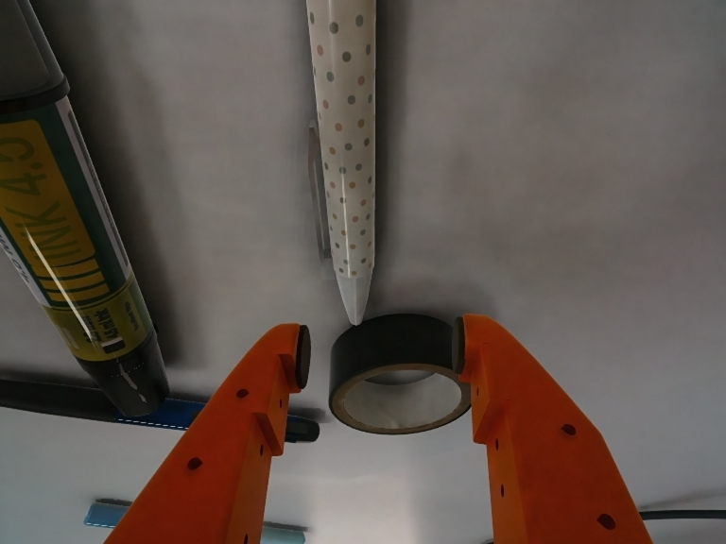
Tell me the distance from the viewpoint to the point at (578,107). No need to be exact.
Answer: About 8 centimeters.
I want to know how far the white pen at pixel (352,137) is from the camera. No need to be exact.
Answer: About 7 centimeters.
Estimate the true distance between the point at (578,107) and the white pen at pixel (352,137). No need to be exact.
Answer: About 5 centimeters.
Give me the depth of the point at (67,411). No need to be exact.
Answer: About 13 centimeters.
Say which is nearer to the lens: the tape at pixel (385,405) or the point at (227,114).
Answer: The point at (227,114).
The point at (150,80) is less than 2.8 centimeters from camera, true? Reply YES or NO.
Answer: NO.
